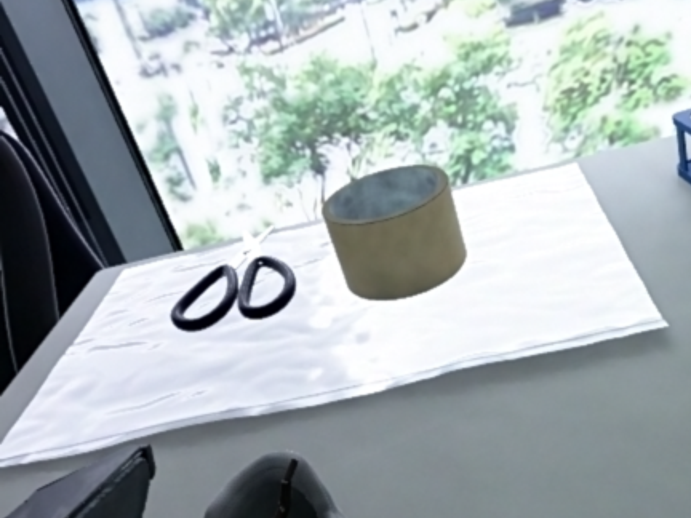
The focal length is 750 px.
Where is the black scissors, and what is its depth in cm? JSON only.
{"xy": [240, 258], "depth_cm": 60.3}
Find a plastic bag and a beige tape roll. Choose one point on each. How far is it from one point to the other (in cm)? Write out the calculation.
Plastic bag: at (319, 347), depth: about 46.3 cm
Beige tape roll: at (384, 221), depth: about 45.9 cm
Difference in the image plane: about 8.8 cm
Depth difference = 46.3 - 45.9 = 0.4 cm
Straight-line distance = sqrt(difference in the image plane^2 + depth difference^2) = sqrt(8.8^2 + 0.4^2) = 8.8 cm
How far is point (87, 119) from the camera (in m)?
1.026
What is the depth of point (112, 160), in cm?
107.0
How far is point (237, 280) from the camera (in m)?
0.561
